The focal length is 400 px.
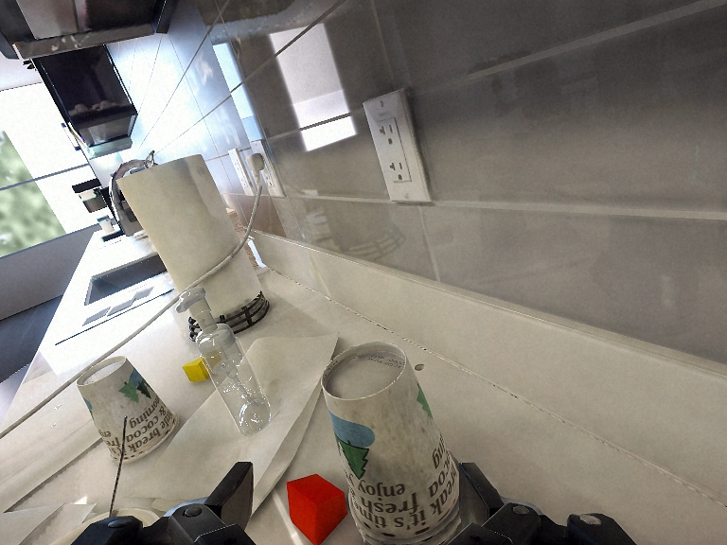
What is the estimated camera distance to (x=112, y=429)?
49.5 cm

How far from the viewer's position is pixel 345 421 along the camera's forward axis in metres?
0.247

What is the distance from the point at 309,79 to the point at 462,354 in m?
0.401

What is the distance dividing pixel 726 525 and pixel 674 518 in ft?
0.092

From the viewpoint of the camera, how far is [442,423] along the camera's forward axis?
41.8 cm

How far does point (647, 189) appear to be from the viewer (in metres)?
0.246

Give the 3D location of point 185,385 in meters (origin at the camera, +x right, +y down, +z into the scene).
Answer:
(-0.290, 0.184, 0.647)

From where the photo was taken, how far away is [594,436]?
13.87 inches

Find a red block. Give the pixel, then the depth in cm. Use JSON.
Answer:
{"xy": [313, 501], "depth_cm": 33.3}

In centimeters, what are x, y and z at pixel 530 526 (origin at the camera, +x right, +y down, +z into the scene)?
(4.8, 7.3, 11.4)

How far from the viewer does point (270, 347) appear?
638 mm

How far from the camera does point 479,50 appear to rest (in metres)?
0.299

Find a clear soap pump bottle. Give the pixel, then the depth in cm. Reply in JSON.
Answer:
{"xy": [236, 365], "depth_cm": 46.8}

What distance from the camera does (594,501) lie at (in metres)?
0.304

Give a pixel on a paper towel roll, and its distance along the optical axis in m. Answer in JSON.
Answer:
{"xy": [203, 223], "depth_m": 0.712}

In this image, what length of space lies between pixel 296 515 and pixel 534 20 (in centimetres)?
42.2

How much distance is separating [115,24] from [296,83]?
648 millimetres

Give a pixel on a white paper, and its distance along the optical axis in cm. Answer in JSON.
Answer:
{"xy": [10, 483], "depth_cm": 52.9}

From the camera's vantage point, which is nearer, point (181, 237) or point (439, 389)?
point (439, 389)

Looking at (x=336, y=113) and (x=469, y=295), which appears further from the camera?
(x=336, y=113)

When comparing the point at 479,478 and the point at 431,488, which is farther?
the point at 431,488
